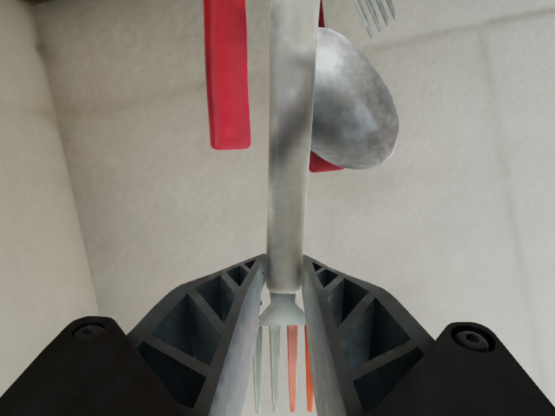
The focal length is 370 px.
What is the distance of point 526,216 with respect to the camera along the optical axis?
10.43 inches

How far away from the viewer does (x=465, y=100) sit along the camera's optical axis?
0.845ft

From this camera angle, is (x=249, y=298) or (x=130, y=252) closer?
(x=249, y=298)

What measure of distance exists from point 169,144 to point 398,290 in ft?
0.65

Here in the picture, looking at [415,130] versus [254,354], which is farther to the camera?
[415,130]

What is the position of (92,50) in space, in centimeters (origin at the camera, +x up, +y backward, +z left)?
(11.4, -26.4, 13.3)

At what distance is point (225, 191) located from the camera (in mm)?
271

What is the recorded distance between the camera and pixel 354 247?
0.27m

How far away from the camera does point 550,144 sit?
0.849ft

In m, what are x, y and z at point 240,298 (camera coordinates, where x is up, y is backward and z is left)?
(-0.019, -0.077, 0.008)

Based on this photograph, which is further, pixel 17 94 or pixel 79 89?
pixel 79 89

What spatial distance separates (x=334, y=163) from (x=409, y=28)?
0.16 metres

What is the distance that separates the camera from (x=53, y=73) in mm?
267

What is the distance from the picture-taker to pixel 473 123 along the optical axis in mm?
259

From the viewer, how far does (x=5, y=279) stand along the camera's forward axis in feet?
0.67

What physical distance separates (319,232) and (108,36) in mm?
208

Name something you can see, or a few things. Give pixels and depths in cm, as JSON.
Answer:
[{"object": "red handled knife", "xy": [217, 35], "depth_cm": 13.2}, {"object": "flat handled fork", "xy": [287, 179], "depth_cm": 10.1}]

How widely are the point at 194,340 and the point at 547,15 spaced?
0.31 meters
